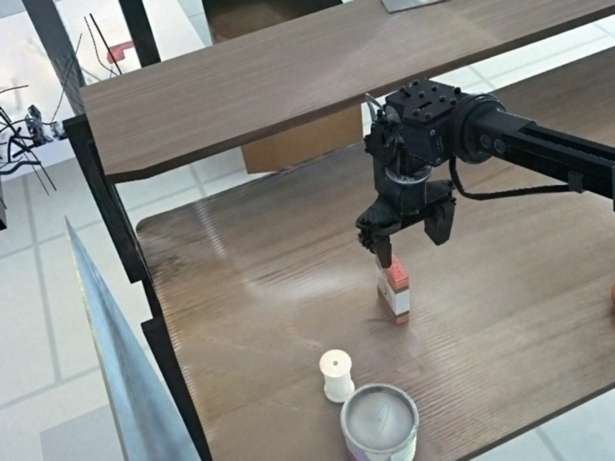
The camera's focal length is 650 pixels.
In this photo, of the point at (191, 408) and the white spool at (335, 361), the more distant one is the point at (191, 408).
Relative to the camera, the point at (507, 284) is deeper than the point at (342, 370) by 11 cm.
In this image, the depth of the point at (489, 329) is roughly 68 cm.
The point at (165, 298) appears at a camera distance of 76 cm.
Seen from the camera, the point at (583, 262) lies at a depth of 73 cm.
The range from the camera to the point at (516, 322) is 68 cm.
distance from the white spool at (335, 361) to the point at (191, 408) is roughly 31 cm
